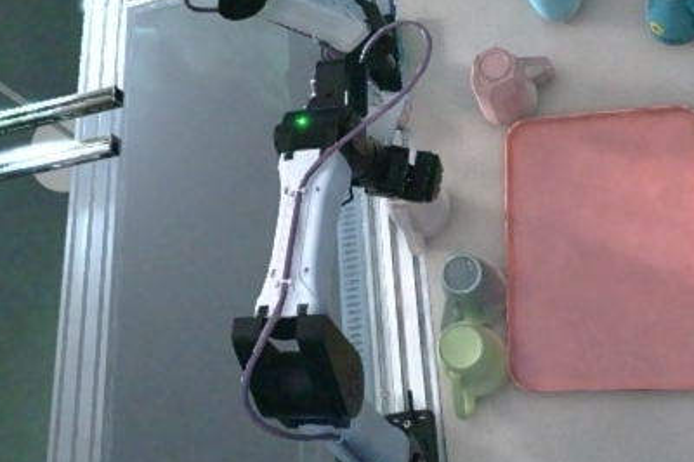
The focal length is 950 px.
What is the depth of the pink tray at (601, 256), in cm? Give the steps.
Real size ≈ 37.9 cm
Opposite edges: (605, 111), (620, 392)
Size in the image = √((620 − 605)² + (392 − 111)²) = 281 px
Depth = focal length × real size / size in the image = 950 × 37.9 / 281 = 128.1 cm
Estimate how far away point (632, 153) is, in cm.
129.9
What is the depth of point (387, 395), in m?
1.263
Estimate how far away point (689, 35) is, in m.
1.326
